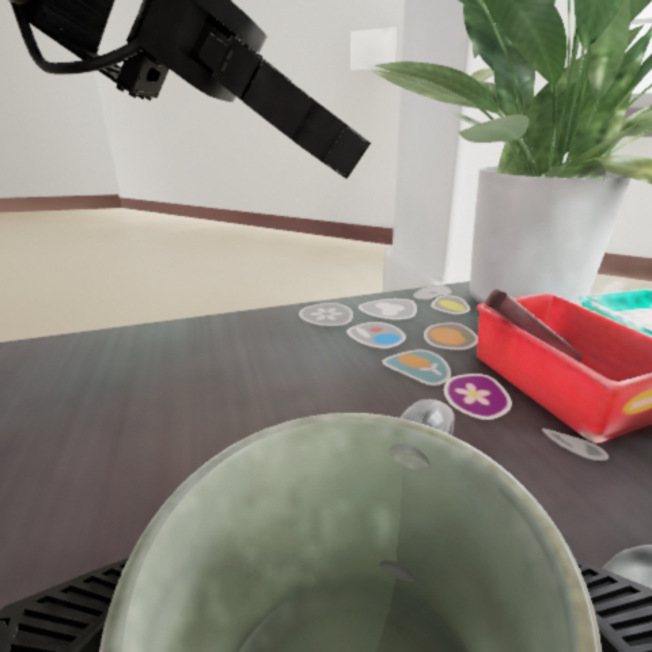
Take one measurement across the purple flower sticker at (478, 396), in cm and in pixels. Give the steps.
Physical size: about 5.3 cm
Edges: (445, 396), (509, 396)
Apparent size = 509 - 445 = 64 px
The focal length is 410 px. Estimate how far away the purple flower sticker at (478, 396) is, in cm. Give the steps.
Depth = focal length * physical size / apparent size = 410 * 5.3 / 64 = 34.0 cm
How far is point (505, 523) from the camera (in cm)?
10.7
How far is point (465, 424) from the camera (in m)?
0.314
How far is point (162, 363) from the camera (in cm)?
39.3
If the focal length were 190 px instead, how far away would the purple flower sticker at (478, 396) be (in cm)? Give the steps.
Depth = focal length * physical size / apparent size = 190 * 5.3 / 64 = 15.7 cm
